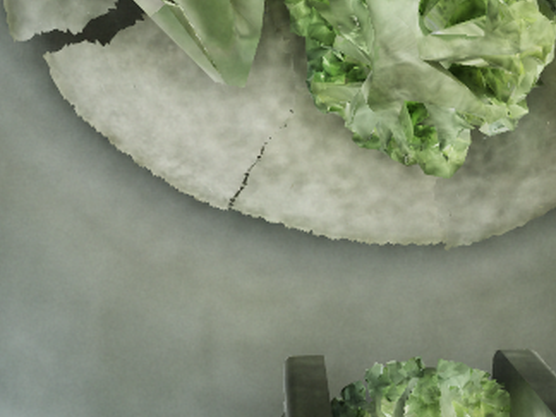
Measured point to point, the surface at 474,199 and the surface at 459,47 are 0.064 m apart.
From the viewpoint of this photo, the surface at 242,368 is 0.211 m away.
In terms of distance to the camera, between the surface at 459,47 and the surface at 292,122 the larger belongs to the surface at 292,122.
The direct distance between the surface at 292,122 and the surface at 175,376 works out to 0.066 m.
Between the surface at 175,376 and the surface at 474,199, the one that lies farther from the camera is the surface at 474,199.
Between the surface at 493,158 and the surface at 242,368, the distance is 0.080 m.
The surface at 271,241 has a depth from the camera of 0.241 m.
